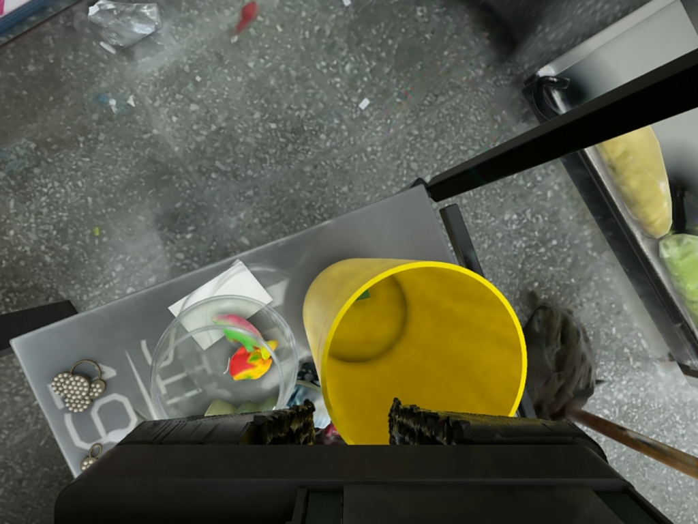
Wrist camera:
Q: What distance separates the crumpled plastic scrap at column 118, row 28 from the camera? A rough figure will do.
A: 58 centimeters
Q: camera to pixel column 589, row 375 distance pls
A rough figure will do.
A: 71 centimeters
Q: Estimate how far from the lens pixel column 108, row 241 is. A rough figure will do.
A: 63 centimeters
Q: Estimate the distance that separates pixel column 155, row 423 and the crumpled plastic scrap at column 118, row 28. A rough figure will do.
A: 71 centimeters
